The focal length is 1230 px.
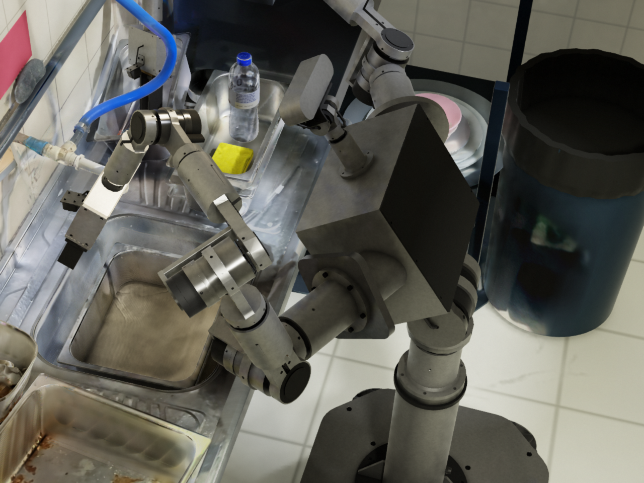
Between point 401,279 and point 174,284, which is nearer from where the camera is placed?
point 174,284

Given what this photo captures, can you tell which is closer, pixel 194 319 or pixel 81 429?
pixel 81 429

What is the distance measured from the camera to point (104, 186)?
1848mm

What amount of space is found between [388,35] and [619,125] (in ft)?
3.572

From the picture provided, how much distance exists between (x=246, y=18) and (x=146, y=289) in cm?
84.7

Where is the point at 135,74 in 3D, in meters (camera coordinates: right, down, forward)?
(-0.388, -0.348, 2.564)

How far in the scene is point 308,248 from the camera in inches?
81.78

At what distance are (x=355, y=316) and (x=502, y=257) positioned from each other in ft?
4.812

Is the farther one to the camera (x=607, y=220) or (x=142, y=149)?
(x=607, y=220)

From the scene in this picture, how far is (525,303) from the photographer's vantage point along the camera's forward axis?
11.180ft

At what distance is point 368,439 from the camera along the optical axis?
280.4cm

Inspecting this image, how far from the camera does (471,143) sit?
10.889ft

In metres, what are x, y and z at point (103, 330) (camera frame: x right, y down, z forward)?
(-0.432, 0.176, 2.439)

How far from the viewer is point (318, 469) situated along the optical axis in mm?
2741

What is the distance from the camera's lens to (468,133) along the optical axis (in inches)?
130.91

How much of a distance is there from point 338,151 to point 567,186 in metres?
1.122

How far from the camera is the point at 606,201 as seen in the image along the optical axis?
3.077m
